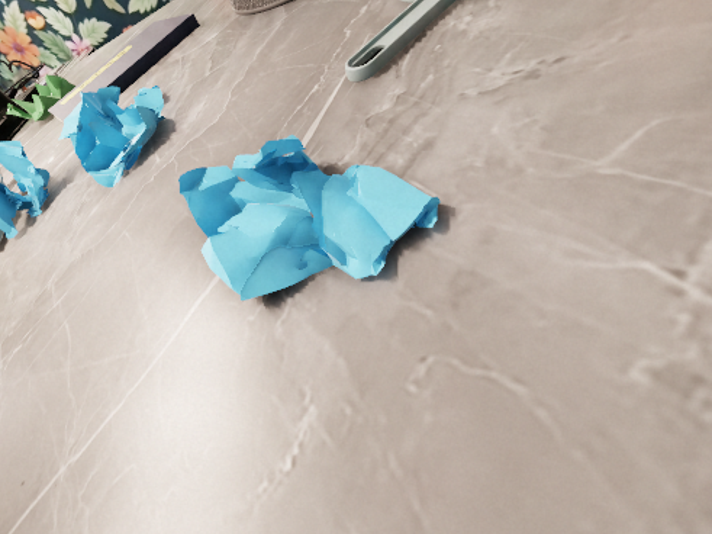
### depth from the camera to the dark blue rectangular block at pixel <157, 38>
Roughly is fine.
roughly 34 cm

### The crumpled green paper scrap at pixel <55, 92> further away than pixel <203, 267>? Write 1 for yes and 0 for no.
1

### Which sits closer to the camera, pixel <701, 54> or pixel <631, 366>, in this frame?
pixel <631, 366>

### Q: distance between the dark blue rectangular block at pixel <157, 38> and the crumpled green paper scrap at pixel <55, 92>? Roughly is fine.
roughly 21 cm

